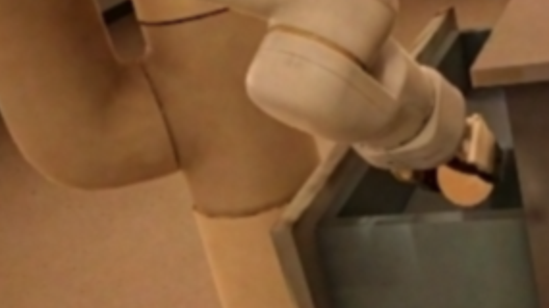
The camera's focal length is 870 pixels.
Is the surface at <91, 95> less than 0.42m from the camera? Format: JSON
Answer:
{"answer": false}
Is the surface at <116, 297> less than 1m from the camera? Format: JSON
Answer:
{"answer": false}
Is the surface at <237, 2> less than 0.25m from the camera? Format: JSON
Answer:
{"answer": false}
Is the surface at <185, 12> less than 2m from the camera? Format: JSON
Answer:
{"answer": true}
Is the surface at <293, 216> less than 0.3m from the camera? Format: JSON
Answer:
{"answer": false}
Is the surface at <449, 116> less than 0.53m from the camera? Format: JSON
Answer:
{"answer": false}
